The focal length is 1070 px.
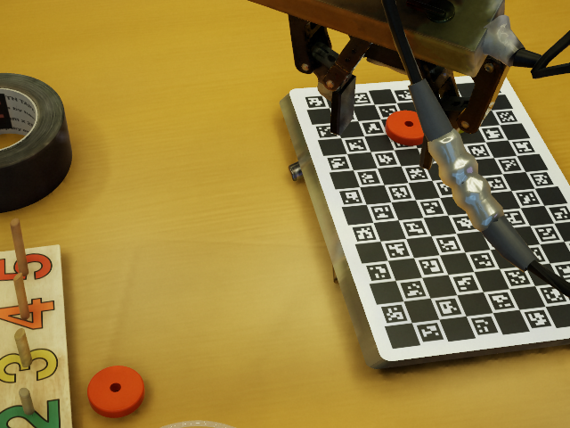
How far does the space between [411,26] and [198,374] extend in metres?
0.325

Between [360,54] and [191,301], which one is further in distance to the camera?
[191,301]

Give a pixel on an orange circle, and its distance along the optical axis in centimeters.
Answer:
(118,407), 70.1 centimeters

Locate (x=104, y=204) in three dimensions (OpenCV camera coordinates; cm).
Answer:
(-14.4, -0.7, 84.9)

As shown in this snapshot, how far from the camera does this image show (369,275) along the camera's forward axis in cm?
77.1

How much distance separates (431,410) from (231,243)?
0.206 metres

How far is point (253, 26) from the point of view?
40.21 inches

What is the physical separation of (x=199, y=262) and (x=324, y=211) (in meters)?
0.104

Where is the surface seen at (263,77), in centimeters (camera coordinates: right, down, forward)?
(-2.0, -12.4, 96.6)

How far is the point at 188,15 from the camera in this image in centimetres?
103.3

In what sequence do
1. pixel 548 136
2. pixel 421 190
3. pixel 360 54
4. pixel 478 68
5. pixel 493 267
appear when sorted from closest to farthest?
pixel 478 68 < pixel 360 54 < pixel 493 267 < pixel 421 190 < pixel 548 136

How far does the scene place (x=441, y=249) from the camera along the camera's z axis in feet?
2.610

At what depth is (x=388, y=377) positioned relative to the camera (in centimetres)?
73.2

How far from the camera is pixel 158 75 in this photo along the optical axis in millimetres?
967

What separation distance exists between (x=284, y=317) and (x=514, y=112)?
29.9 cm

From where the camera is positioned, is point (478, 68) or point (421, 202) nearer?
point (478, 68)

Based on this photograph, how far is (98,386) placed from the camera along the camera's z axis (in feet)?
2.339

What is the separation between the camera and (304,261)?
0.807 meters
